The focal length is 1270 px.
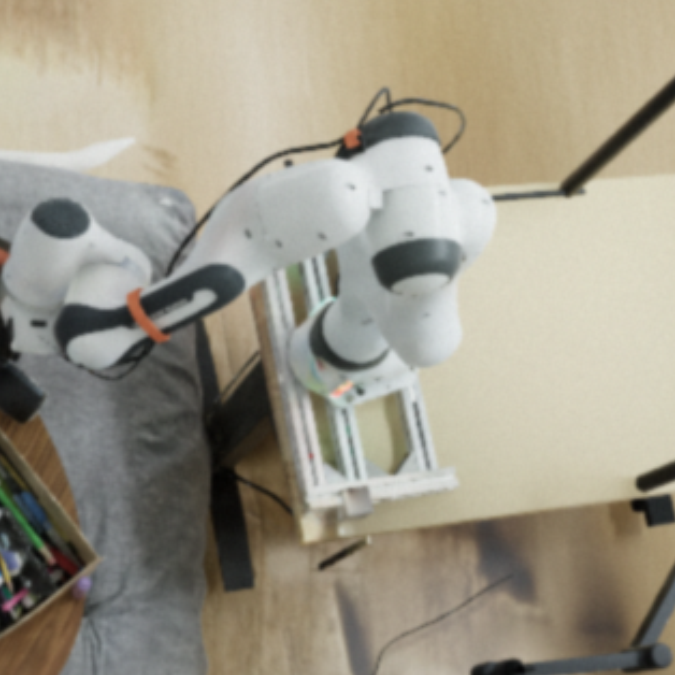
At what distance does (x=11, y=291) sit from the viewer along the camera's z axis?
159.9 cm

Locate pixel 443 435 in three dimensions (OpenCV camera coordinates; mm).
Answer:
(186, 172, 2217)

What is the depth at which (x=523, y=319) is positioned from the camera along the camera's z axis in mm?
2341

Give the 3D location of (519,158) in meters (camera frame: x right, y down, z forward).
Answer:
(0.476, -0.470, 3.388)

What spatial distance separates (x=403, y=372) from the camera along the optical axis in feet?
7.022

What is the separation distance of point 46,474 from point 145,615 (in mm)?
541

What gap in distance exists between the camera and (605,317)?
2396mm

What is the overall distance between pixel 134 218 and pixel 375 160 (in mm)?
1107

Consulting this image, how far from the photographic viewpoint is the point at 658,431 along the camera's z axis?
2352 mm

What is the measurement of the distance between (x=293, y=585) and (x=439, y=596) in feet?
1.166

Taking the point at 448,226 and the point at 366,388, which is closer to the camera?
the point at 448,226

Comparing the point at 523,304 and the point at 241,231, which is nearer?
the point at 241,231

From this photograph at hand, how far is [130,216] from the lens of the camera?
2491mm

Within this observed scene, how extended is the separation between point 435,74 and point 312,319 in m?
1.486

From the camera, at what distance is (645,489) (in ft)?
7.485

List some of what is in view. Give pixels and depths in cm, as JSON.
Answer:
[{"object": "brown cardboard box", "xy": [44, 497], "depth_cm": 173.7}]

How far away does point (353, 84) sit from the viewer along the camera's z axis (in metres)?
3.295

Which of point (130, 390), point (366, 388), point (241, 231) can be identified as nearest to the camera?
point (241, 231)
